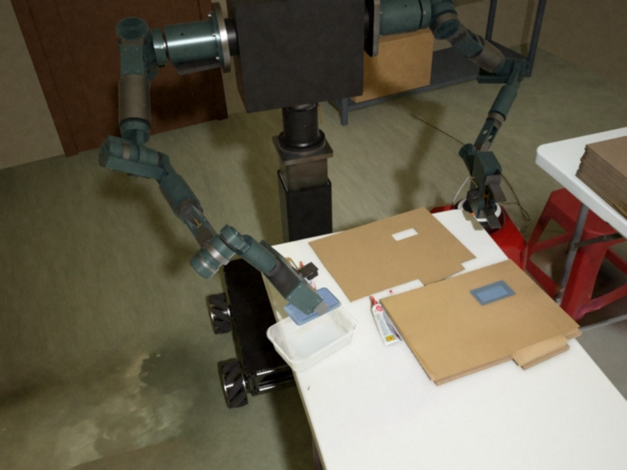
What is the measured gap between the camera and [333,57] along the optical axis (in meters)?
1.444

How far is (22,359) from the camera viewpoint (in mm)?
2262

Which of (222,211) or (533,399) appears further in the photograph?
(222,211)

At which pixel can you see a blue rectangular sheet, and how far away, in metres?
[489,294], 1.352 metres

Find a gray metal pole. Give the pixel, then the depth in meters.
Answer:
[570, 254], 1.906 meters

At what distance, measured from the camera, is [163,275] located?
261.7 centimetres

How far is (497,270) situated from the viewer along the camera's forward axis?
1420 millimetres

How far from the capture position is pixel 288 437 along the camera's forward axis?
194.8cm

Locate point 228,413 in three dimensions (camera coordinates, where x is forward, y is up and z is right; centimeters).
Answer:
(203.3, -62.9, -30.1)

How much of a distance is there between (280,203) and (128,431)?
960 mm

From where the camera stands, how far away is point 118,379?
2167 millimetres

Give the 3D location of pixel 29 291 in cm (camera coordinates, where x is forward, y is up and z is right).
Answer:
(256.6, -25.2, -126.4)

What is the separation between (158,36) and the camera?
1.358 m

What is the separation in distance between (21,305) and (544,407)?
219.8 centimetres

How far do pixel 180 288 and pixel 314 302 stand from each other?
1.572 m

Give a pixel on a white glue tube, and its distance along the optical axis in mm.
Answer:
(386, 328), 1291 mm

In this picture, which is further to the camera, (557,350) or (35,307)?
(35,307)

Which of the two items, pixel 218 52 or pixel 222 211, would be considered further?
pixel 222 211

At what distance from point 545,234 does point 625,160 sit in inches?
46.23

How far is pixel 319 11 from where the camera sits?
53.78 inches

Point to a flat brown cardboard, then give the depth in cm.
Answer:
[518, 324], 128.1 cm
